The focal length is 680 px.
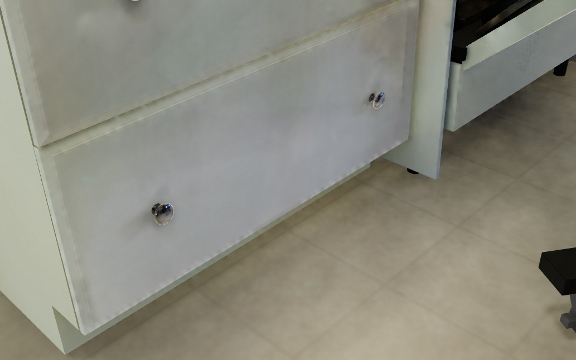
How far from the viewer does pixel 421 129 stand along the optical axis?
53.32 inches

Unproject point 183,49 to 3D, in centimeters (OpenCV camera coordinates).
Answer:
(-13.2, -16.5, 85.7)

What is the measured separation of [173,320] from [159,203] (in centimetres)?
25.3

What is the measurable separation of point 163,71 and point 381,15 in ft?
1.508

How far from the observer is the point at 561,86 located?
181.6 cm

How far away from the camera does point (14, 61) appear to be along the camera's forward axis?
0.712 metres

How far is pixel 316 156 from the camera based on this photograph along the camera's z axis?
1.156m

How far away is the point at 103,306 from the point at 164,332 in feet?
0.559

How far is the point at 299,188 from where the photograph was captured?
115.2cm

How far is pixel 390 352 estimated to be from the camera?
102.7 centimetres

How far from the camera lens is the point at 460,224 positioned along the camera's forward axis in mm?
1300

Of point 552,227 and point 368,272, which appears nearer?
point 368,272

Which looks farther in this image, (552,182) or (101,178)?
(552,182)

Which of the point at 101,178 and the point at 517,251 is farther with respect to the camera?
the point at 517,251

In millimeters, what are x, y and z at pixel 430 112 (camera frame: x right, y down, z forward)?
(275, -130, 1322)

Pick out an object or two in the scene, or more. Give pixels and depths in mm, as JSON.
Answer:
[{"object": "oven", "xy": [531, 11], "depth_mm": 1122}]

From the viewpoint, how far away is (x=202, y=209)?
3.261ft

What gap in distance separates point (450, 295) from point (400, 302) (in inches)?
3.41
